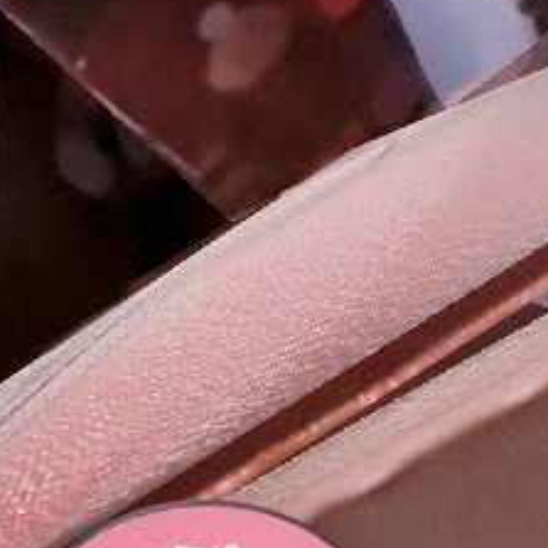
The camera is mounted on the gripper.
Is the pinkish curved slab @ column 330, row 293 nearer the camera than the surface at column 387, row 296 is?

no

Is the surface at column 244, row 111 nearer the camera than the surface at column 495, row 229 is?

no

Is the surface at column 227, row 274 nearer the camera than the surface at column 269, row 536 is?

no

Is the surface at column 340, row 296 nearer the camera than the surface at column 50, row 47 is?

yes

